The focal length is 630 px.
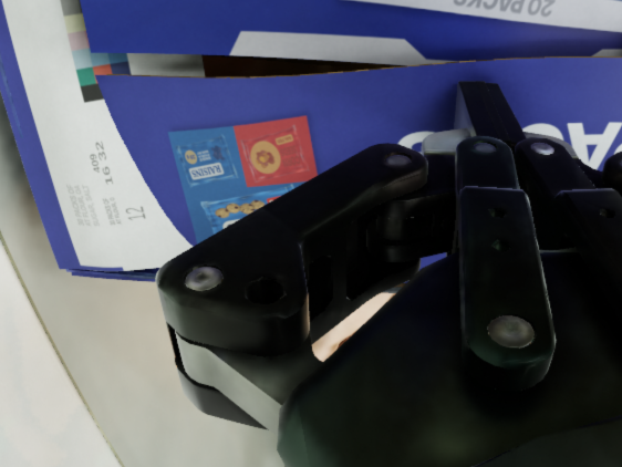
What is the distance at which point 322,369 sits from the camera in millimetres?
83

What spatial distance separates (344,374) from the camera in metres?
0.08

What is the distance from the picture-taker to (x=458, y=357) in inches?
3.17

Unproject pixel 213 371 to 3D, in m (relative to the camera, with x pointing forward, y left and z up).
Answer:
(0.096, 0.015, -0.021)

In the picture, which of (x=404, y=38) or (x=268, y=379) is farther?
(x=404, y=38)

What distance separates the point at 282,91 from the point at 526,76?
0.218 feet

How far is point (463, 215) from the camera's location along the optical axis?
0.322ft

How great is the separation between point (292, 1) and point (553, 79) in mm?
73

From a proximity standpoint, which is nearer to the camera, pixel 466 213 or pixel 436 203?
pixel 466 213

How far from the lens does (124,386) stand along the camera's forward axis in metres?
0.30

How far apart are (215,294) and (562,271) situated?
5.4 cm

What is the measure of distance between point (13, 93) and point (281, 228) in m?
0.12

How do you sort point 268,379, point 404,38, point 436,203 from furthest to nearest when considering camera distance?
point 404,38, point 436,203, point 268,379

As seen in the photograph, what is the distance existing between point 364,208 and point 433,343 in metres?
0.04

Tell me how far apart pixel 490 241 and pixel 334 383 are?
0.106 feet

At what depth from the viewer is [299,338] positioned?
0.298 ft

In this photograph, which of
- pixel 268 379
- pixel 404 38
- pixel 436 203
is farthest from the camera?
pixel 404 38

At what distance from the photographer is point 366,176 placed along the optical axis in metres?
0.12

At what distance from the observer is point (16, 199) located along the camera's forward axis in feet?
0.72

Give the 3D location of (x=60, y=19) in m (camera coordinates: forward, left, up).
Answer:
(0.162, 0.072, 0.059)

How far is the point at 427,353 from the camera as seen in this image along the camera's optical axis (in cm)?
8.2

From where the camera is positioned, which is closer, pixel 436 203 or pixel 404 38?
pixel 436 203

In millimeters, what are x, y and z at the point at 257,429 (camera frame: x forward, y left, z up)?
(561, 51, -180)
